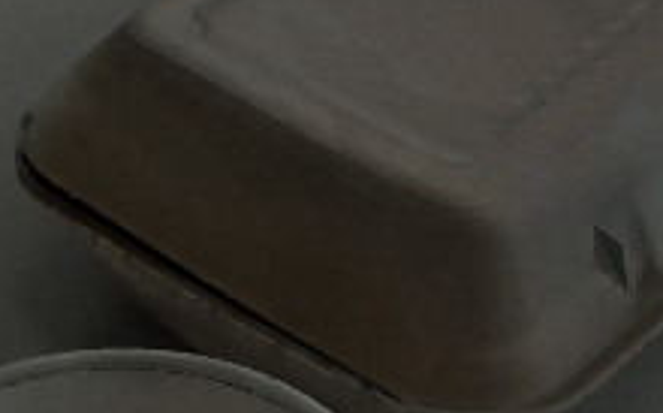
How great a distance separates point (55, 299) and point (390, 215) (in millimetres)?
121

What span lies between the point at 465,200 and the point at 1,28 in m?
0.227

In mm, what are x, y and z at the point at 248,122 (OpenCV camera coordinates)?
(-17, -17, 376)

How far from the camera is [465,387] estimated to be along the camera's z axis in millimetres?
354

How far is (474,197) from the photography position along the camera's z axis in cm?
35.2

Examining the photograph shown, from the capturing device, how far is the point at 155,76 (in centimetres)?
39.0

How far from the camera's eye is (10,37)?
0.532m

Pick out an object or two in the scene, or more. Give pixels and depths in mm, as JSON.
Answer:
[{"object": "takeout container", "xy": [507, 227], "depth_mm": 353}]

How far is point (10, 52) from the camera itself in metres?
0.526

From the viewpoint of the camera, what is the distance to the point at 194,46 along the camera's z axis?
0.390 m

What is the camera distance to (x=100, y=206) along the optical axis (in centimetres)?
39.7

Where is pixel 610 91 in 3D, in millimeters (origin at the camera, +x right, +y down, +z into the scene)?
(57, -24, 377)

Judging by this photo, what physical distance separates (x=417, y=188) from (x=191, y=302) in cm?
6.8

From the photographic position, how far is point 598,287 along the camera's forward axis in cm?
36.6

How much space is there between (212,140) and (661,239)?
3.74 inches
